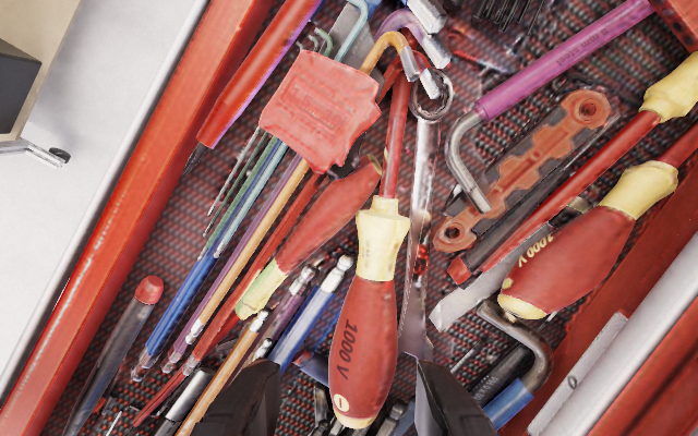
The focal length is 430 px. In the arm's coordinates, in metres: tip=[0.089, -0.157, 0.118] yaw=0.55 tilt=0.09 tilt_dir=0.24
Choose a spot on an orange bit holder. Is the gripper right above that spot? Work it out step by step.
Orange bit holder: pixel (574, 125)
Going straight down, the gripper lands at: (340, 333)
Error right in the picture ≈ 0.113 m
Error up in the picture ≈ 0.095 m
Picture right, in the arm's axes = (cos(yaw), sin(yaw)) = (cos(0.55), sin(0.55)) = (0.853, 0.523)
Picture up, in the arm's axes = (-sin(yaw), cos(yaw)) = (-0.523, 0.853)
Move = error right × picture right + error up × picture up = 0.113 × (0.853, 0.523) + 0.095 × (-0.523, 0.853) = (0.047, 0.140) m
Target = tip + move = (0.089, -0.157) + (0.047, 0.140) = (0.136, -0.017) m
Distance to move = √(0.047² + 0.140²) = 0.148 m
Lined up (within 0.02 m)? 0.148 ≥ 0.02, so no
